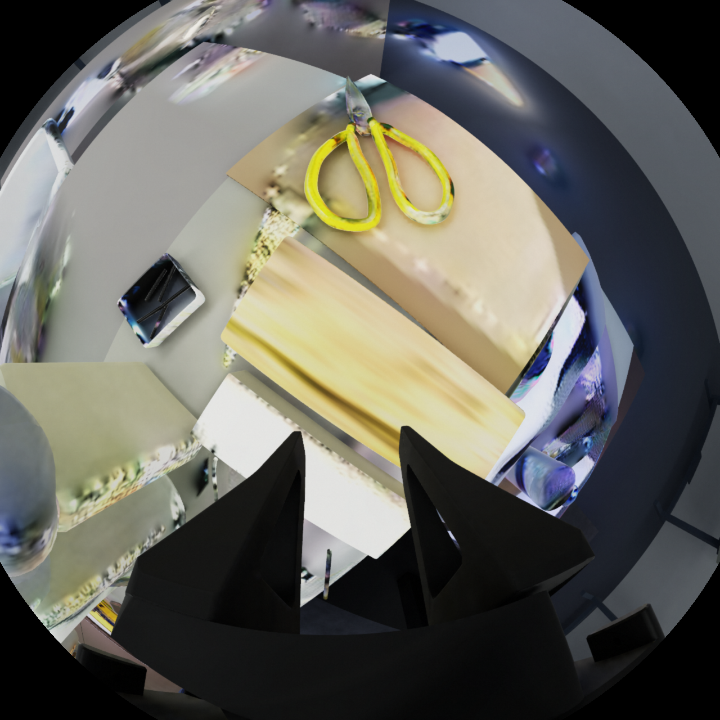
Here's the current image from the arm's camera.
The blue-grey cylinder at <582, 448> is at a depth of 0.43 m.
The light yellow block at <349, 355> is at a depth of 0.15 m.
The yellow handled scissors at <361, 109> is at a depth of 0.17 m.
